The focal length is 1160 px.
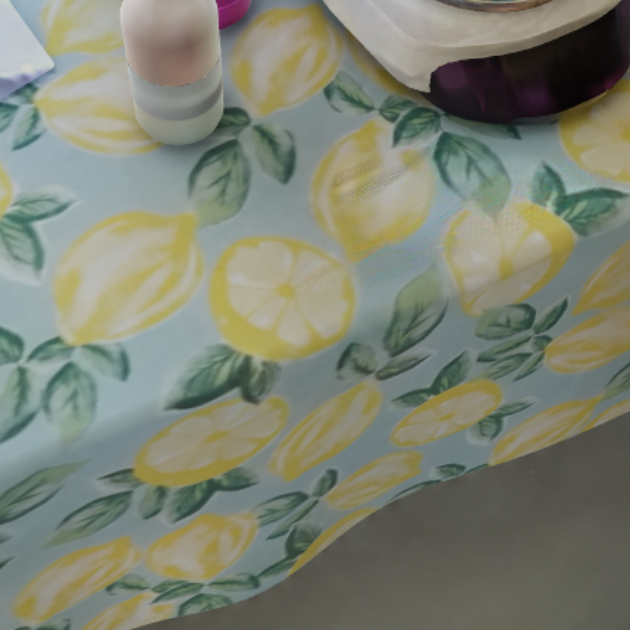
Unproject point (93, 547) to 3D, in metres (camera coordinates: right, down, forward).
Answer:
(-0.120, 0.124, 0.664)

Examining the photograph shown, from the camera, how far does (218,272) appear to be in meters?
0.605

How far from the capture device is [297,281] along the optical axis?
0.603 meters

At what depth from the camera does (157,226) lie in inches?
24.29

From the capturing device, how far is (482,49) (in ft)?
2.041

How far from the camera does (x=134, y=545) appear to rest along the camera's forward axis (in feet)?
2.248

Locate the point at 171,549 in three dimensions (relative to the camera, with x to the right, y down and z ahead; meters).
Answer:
(-0.083, 0.135, 0.709)

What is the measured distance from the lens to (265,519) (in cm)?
72.5

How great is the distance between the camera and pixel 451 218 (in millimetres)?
623

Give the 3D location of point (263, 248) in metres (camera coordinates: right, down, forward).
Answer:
(-0.027, -0.035, 0.612)

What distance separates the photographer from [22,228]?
24.19 inches

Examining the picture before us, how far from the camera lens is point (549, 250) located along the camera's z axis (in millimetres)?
620
